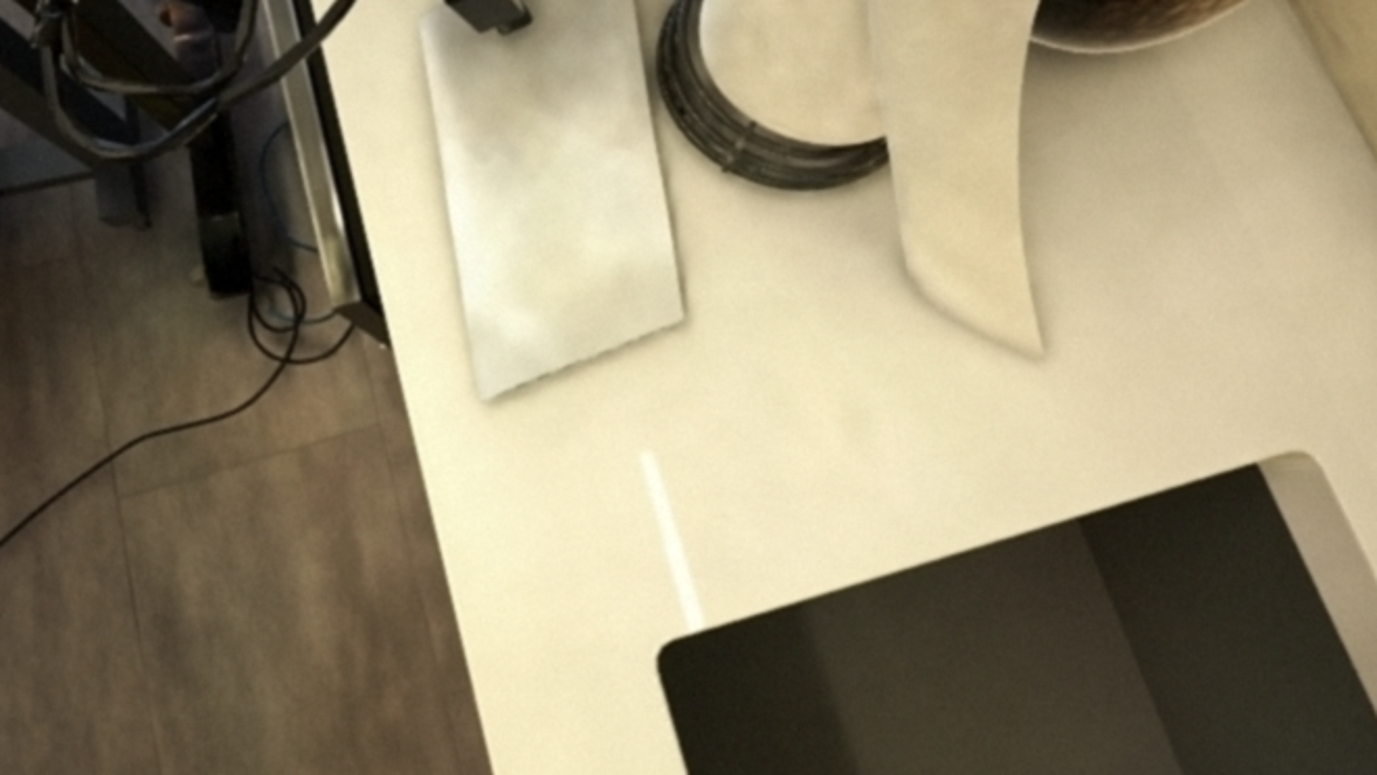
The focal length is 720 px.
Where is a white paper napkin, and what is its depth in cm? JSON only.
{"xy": [590, 248], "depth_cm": 41.6}
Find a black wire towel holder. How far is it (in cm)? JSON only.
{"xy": [676, 23], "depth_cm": 43.6}
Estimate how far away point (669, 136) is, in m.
0.44
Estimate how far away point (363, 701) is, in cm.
117.3
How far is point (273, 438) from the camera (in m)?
1.26
